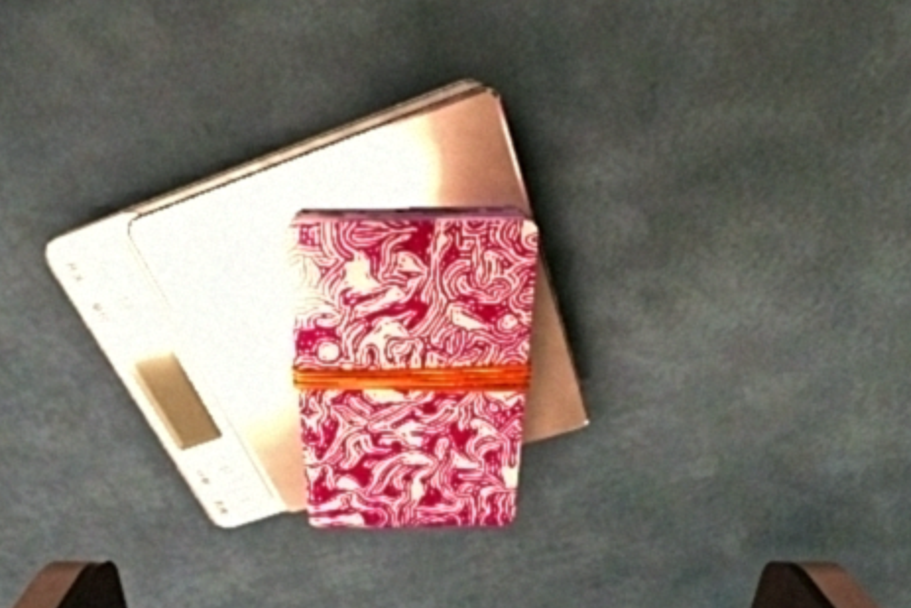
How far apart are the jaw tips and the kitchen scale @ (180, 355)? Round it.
4 inches
